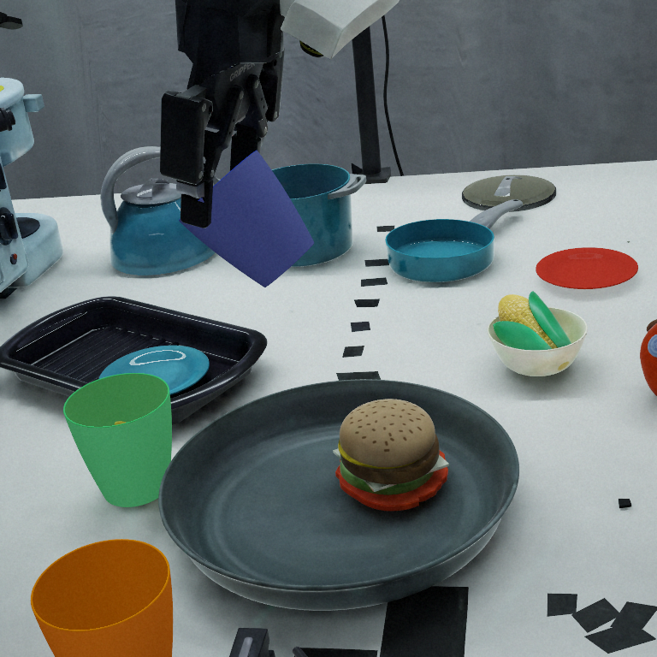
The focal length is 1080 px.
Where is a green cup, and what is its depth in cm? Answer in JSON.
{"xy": [140, 465], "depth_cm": 78.0}
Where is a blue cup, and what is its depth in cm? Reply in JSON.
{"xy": [267, 219], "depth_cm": 76.9}
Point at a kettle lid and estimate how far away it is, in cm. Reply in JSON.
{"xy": [157, 194], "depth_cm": 120.1}
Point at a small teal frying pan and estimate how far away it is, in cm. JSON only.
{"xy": [414, 257], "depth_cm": 109.1}
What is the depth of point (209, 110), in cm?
70.8
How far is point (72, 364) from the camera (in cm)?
101.9
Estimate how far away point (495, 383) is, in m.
0.91
